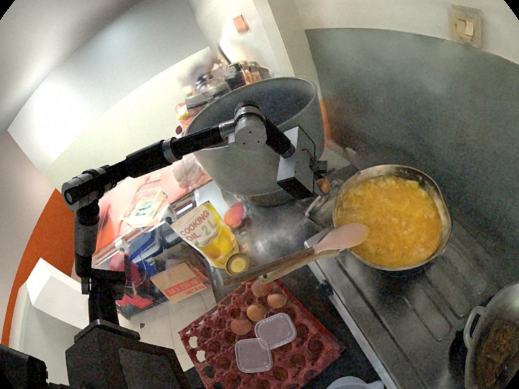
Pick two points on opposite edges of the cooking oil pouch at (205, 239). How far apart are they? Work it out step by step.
Real size ≈ 12.5 cm
Edges: (195, 248), (226, 225)
Size in pixels = √((226 − 195)² + (248 − 225)²) = 39 px
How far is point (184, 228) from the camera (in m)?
0.582
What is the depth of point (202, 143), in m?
0.360
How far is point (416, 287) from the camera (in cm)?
36.5
